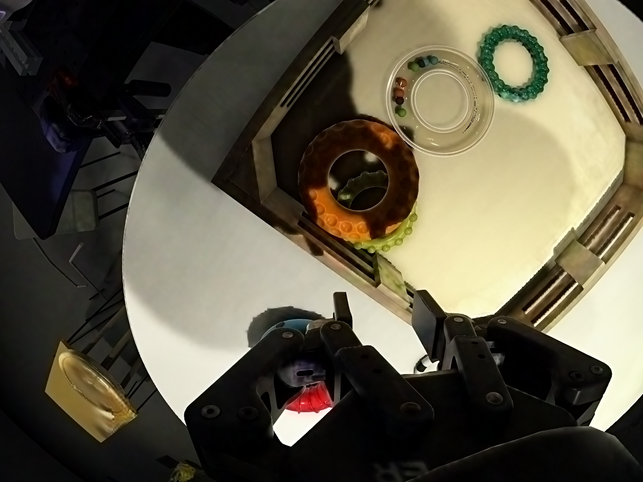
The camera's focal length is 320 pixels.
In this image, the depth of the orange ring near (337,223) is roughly 22.5 cm.
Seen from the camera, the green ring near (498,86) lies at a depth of 19.5 cm.
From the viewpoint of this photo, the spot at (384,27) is 19.7 cm away.
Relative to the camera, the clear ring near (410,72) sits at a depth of 19.1 cm.
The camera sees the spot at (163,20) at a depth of 23.6 cm.
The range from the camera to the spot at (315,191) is 22.4 cm.
